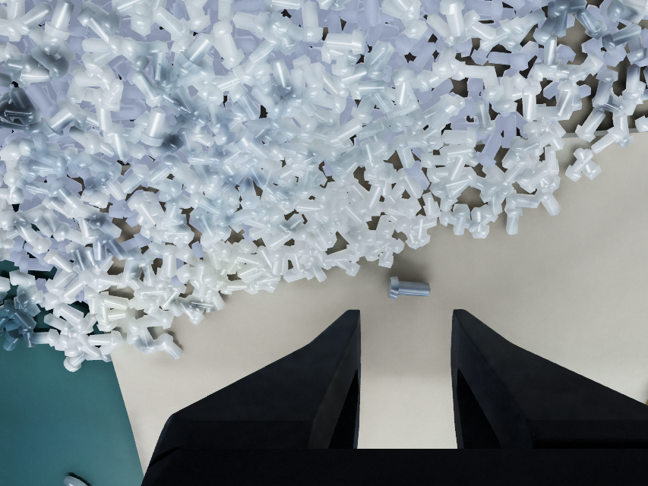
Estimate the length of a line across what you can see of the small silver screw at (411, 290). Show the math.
Real size ≈ 1.0 cm
Opposite edges: (387, 286), (428, 294)
Apparent size = √((428 - 387)² + (294 - 286)²) = 42 px
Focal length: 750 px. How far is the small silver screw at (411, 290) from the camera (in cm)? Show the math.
Depth = focal length × real size / apparent size = 750 × 1.0 / 42 = 17.9 cm
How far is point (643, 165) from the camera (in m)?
0.169
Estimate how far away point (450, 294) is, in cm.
18.7
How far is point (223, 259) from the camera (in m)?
0.174
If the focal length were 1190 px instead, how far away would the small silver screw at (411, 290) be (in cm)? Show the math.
Depth = focal length × real size / apparent size = 1190 × 1.0 / 42 = 28.3 cm
